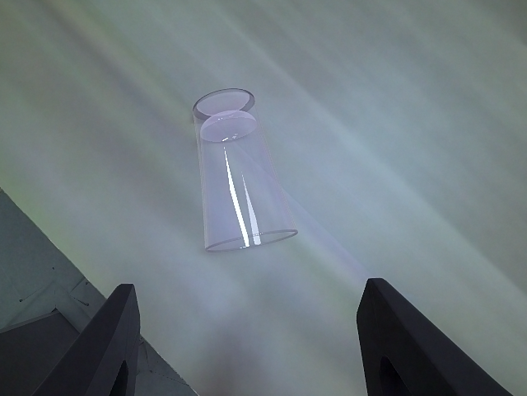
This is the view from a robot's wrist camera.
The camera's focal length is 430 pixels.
How much left-right adjustment before the fingers are lined up with the clear shot glass at (264, 218)? I need it in mm.
=> right: 8 mm
Along the approach axis, how far is the clear shot glass at (264, 218) ahead of the jaws? I need it in mm.
=> 45 mm
What's the approach-axis offset to point (494, 268) from the fingertips? I need it in mm.
=> 54 mm
In this image, is point (185, 0) less than 300 mm from the tips of the fingers? True or false?
=> true
How much does the wrist need to advance for the fingertips to be even with point (514, 258)? I need it in mm.
=> 57 mm
left or right of the gripper, point (514, 258)?
=> right
Could you tell me how far to the left or right point (494, 268) is from the fingers? I need it in mm.
=> right: 101 mm
